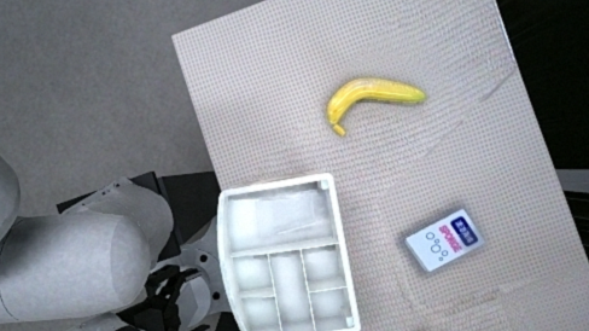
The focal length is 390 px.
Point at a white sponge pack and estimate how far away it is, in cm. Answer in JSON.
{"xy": [443, 250], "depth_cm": 70.7}
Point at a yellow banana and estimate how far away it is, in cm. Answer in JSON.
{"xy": [339, 108], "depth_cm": 71.5}
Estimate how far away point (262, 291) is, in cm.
54.8
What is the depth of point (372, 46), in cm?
74.5
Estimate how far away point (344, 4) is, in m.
0.750
